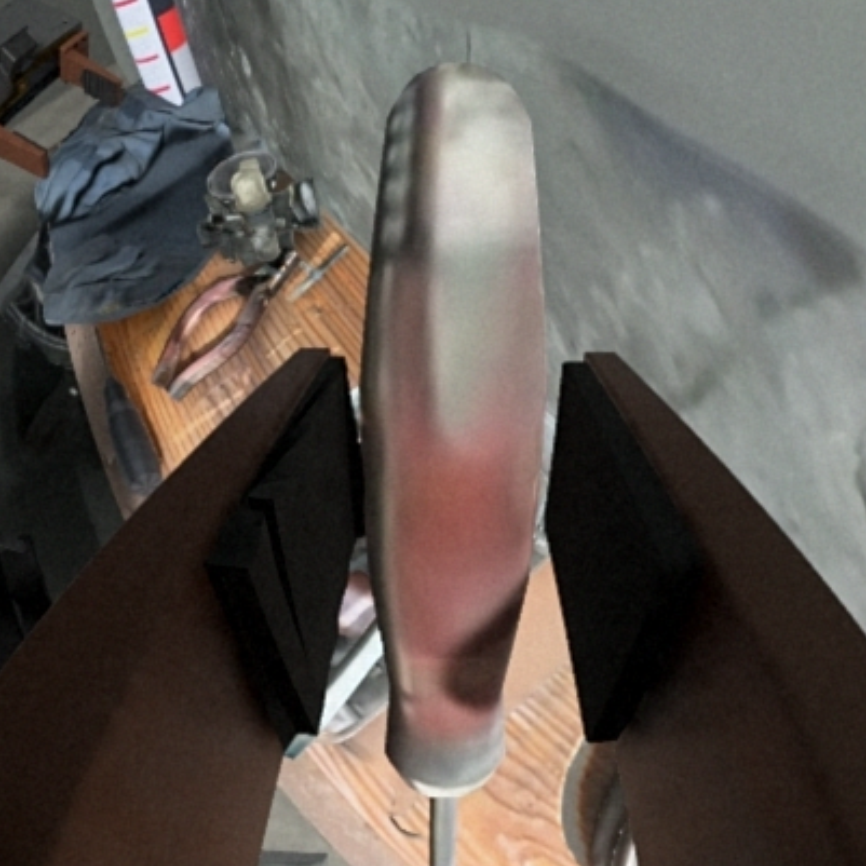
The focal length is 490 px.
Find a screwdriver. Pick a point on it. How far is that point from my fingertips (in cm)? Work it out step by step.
Where the fingertips would meet: pixel (456, 447), depth ≈ 6.4 cm
Screwdriver: pixel (445, 720), depth ≈ 5.6 cm
Ahead = object depth - fingertip depth = 5.6 - 6.4 = -0.8 cm
Right of the fingertips ≈ -0.1 cm
Down from the fingertips ≈ 3.7 cm
Total distance = √(ahead² + right² + down²) = √((-0.8)² + (-0.1)² + 3.7²) = 3.8 cm
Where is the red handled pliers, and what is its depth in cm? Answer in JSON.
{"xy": [245, 286], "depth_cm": 32.5}
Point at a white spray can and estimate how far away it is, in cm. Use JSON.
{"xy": [178, 74], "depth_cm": 43.5}
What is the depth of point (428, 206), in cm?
6.2
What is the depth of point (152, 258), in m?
0.359
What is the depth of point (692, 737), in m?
0.024
